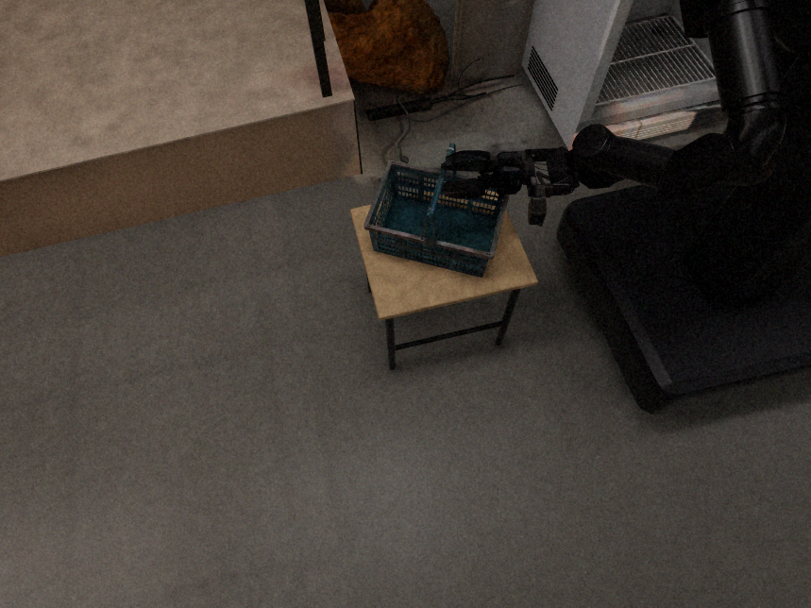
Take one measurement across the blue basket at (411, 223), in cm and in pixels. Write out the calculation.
True size: about 29.6 cm
Edge pixels: (373, 200), (500, 232)
Apparent size = sqrt((500 - 373)^2 + (232 - 200)^2) = 131 px
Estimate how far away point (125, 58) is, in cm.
205.2
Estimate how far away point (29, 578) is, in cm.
157.1
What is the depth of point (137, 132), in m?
1.859
